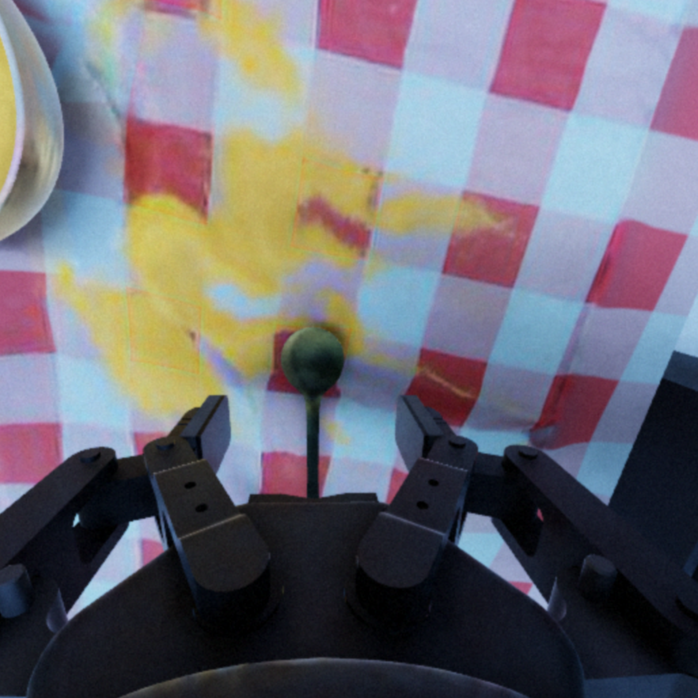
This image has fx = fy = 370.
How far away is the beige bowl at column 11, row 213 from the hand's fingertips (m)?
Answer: About 0.136 m.
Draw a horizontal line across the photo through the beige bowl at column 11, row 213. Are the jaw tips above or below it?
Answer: Below.
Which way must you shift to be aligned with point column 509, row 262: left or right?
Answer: Right.
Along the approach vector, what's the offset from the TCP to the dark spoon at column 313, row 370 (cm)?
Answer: About 5.6 cm.
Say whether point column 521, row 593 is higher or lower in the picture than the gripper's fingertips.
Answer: Lower.
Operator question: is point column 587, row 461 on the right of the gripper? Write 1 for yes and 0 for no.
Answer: 1
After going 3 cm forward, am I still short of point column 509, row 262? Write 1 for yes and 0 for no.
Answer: 1
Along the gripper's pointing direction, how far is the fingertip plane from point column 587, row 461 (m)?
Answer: About 0.058 m.
